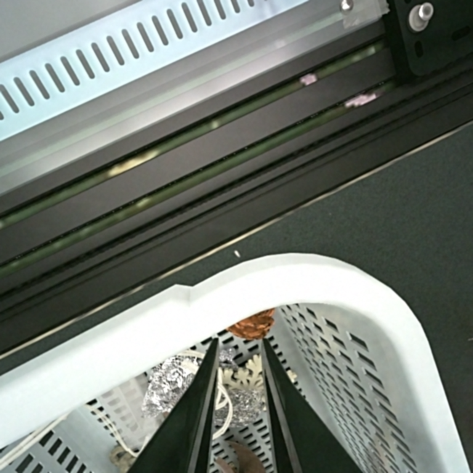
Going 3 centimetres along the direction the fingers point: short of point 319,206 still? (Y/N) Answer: Y.
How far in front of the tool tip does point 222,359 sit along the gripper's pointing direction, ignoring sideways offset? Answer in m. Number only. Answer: 0.022
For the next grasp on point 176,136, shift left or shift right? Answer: left
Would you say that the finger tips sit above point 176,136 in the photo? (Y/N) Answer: N.
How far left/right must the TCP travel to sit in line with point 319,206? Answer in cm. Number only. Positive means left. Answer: -6.9
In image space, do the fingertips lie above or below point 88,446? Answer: Above.
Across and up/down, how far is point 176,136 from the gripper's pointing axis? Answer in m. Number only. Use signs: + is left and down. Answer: 0.048, -0.118
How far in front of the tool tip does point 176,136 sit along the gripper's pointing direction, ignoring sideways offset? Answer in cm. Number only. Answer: 8.3
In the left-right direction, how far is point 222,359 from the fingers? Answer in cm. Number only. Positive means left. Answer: 1.4
